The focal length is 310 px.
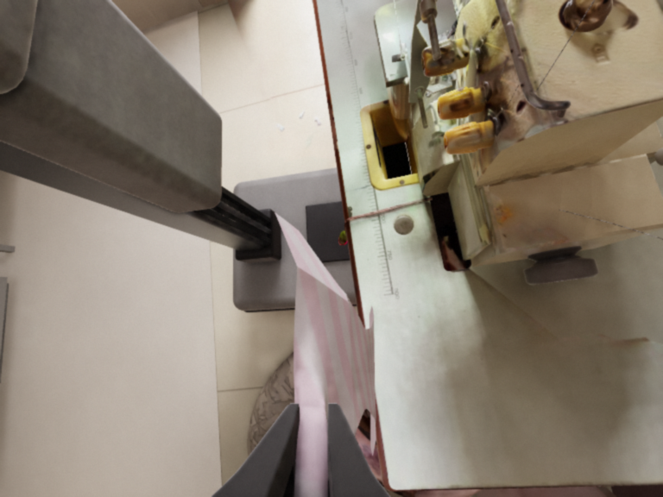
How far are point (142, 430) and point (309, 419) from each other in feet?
5.04

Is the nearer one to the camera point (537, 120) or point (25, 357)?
point (537, 120)

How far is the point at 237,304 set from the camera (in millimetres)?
1038

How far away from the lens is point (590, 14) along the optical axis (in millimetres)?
193

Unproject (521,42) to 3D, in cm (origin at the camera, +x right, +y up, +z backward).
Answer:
(13.0, 14.1, -21.0)

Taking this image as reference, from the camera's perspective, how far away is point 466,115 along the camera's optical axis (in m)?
0.24

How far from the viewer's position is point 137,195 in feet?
1.34

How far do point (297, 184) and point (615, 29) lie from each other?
0.92m

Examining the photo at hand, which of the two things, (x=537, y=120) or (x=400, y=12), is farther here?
(x=400, y=12)

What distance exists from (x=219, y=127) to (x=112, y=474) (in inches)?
58.93

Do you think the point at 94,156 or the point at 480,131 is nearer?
the point at 480,131

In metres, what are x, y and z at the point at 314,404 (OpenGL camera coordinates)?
(-0.005, -0.049, -0.095)

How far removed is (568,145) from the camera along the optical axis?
227 millimetres

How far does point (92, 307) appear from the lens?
1388 mm

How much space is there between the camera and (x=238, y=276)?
1.05 meters

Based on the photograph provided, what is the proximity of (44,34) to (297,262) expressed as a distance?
0.30 metres

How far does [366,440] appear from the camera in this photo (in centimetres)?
62.0
